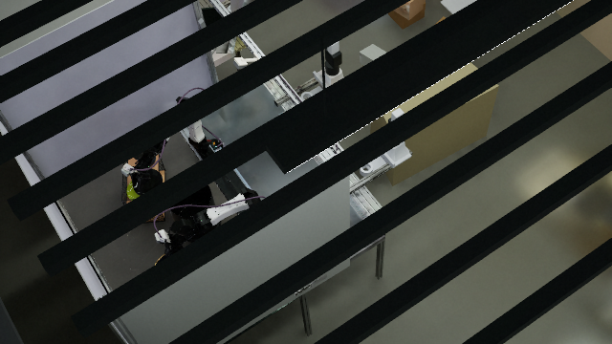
farther target (the point at (x=34, y=167), the point at (x=284, y=259)): point at (x=34, y=167)
depth reading for the point at (x=61, y=29) (meters): 3.53
the point at (x=261, y=272) depth value (meters): 3.43
the point at (x=203, y=59) depth value (meters): 4.24
measured distance the point at (x=284, y=259) to the point at (x=51, y=219) (meters): 0.98
